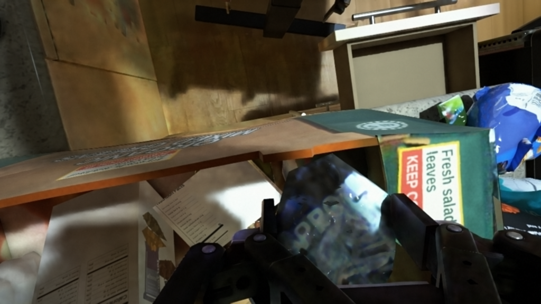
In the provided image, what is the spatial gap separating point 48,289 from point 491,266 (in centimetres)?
44.3

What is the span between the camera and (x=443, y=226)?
0.12m

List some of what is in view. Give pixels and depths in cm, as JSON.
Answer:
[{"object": "drawer", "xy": [422, 71], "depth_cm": 65.2}]

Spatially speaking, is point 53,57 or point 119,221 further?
point 53,57

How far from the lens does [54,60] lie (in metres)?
0.57

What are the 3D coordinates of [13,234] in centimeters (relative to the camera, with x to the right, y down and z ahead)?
(-41.8, 13.4, 50.1)

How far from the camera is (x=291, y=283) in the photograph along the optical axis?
85 mm

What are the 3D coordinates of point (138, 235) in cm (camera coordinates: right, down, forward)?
(-16.6, 10.5, 38.7)

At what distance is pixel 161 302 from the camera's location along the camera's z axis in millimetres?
85

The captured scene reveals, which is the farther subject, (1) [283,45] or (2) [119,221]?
(1) [283,45]

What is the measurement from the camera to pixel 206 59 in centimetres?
131.7

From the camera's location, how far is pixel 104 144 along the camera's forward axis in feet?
2.26

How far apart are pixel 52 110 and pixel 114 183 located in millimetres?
364

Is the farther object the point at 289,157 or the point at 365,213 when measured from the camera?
the point at 289,157

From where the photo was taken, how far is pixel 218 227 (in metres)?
0.44

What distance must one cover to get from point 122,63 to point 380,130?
2.741 feet

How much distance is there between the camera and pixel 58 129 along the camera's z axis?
19.48 inches

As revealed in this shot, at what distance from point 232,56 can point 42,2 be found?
82.1cm
